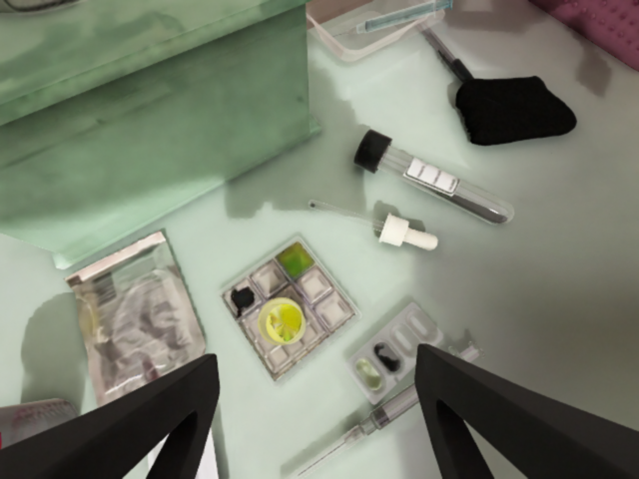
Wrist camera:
depth at the clear square palette tray at (293, 262)	8.2 inches
the black pouch at (501, 117) depth	9.6 inches
camera-to-test tube at (394, 162) distance	8.6 inches
depth at the point at (82, 405)	6.9 inches
